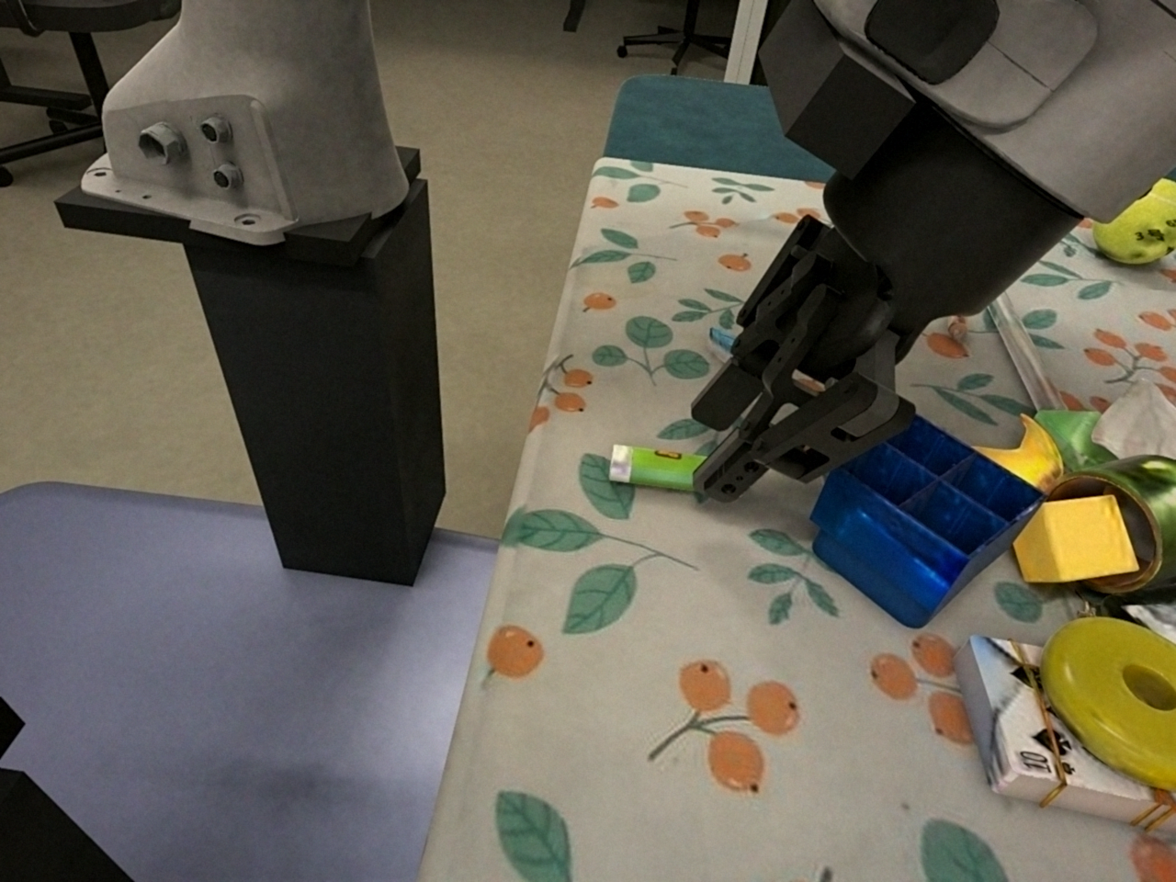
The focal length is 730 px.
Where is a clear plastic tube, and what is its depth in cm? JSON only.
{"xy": [1036, 377], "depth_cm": 44.9}
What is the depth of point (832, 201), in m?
0.257
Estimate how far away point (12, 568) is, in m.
0.741
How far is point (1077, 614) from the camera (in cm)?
33.0
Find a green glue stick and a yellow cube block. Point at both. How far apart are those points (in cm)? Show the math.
Green glue stick: pixel (672, 474), depth ≈ 35.3 cm
Yellow cube block: pixel (1070, 539), depth ≈ 31.3 cm
Difference across the image ≈ 16.9 cm
Depth difference = 35.3 − 31.3 = 4.0 cm
Straight-line distance = √(difference across the image² + depth difference²) = √(16.9² + 4.0²) = 17.4 cm
